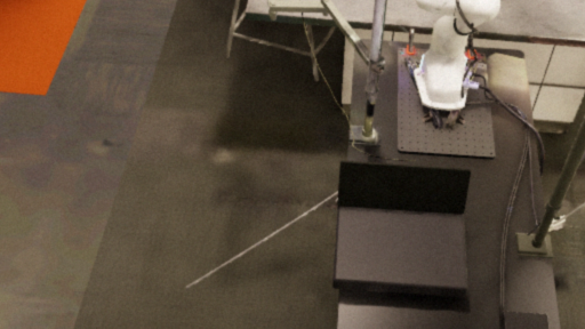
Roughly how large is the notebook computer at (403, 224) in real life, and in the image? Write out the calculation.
Actual span ≈ 34.2 cm
Opposite edges: (399, 292), (407, 164)
Apparent span = √((407 − 399)² + (292 − 164)²) = 128 px
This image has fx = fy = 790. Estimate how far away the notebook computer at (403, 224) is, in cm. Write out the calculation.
Depth = focal length × actual span ÷ apparent span = 790 × 34.2 ÷ 128 = 211.1 cm
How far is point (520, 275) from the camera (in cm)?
220.6
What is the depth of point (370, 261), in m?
2.138
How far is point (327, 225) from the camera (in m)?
3.413
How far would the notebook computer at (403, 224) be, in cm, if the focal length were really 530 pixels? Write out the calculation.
Depth = focal length × actual span ÷ apparent span = 530 × 34.2 ÷ 128 = 141.6 cm
